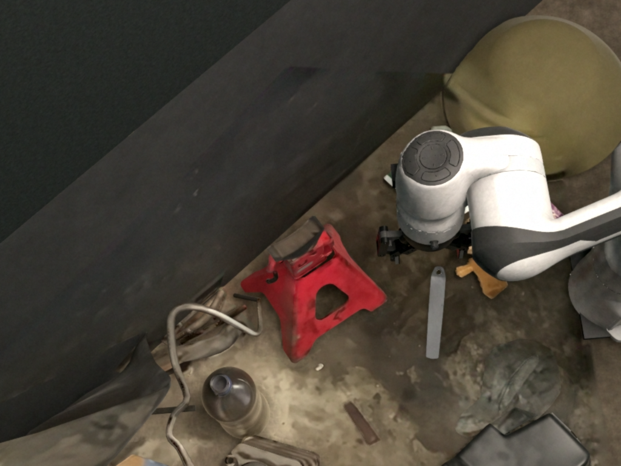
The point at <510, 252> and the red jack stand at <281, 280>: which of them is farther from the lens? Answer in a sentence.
That would be the red jack stand at <281, 280>.
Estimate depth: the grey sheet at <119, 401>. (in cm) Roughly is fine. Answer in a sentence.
It's about 142 cm away.
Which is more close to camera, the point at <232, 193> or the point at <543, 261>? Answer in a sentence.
The point at <543, 261> is the nearer one.
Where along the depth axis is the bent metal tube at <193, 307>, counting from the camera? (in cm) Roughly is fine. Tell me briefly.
Looks like 148 cm.
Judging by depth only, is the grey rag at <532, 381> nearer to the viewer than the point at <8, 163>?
Nope
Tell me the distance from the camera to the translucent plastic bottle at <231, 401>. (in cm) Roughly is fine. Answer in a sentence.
I'd estimate 141 cm.
